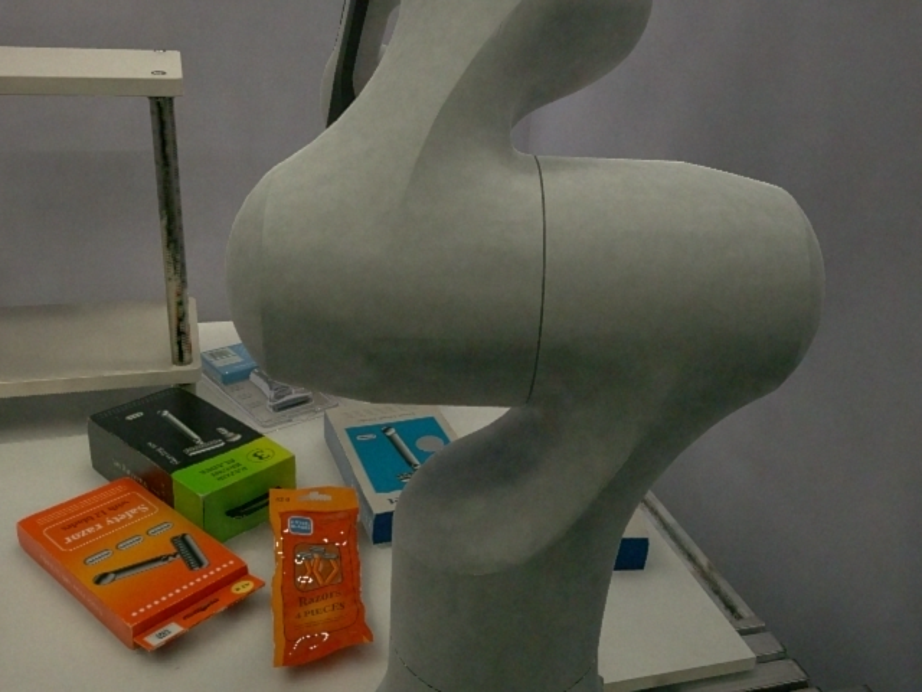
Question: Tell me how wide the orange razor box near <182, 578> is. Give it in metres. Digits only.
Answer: 0.108

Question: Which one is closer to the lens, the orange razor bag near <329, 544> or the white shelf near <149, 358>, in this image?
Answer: orange razor bag

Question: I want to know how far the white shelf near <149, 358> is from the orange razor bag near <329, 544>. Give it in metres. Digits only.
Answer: 0.327

